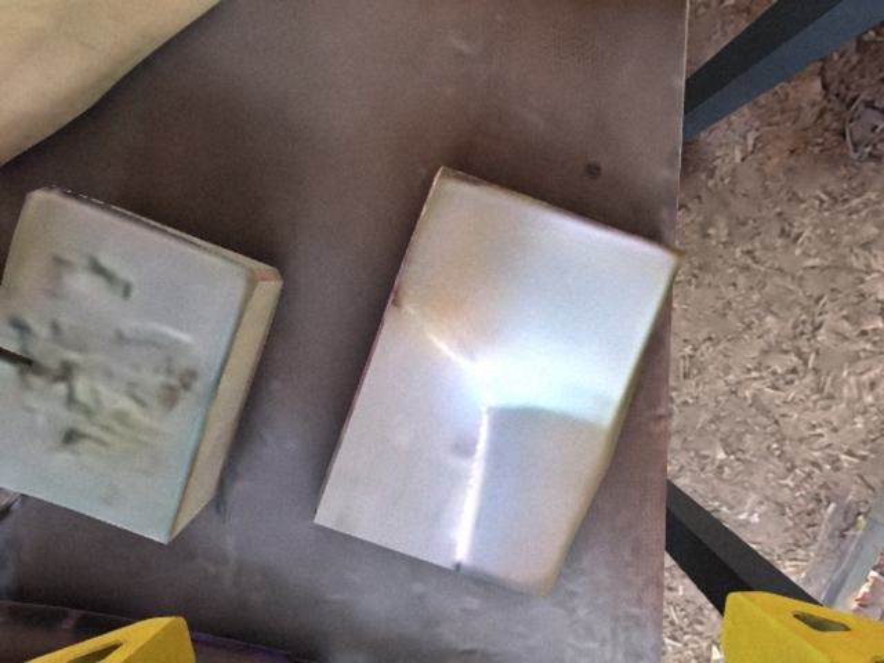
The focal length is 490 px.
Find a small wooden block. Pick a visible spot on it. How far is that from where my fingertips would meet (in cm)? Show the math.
Where the fingertips would meet: at (452, 627), depth ≈ 8.6 cm
Small wooden block: at (101, 394), depth ≈ 13.8 cm
Forward = object depth − fingertip depth = 13.8 − 8.6 = 5.2 cm
Right of the fingertips ≈ -9.8 cm
Down from the fingertips ≈ -3.4 cm
Distance = √(forward² + right² + down²) = √(5.2² + (-9.8)² + (-3.4)²) = 11.6 cm
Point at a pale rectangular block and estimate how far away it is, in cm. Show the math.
Location: (554, 348)
Opposite edges: (434, 563), (561, 208)
Size in the image = √((561 − 434)² + (563 − 208)²) = 377 px
Actual size ≈ 12.3 cm
Depth = focal length × actual size ÷ size in the image = 490 × 12.3 ÷ 377 = 16.0 cm
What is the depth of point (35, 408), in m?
0.137
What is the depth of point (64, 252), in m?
0.135
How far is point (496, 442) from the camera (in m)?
0.159
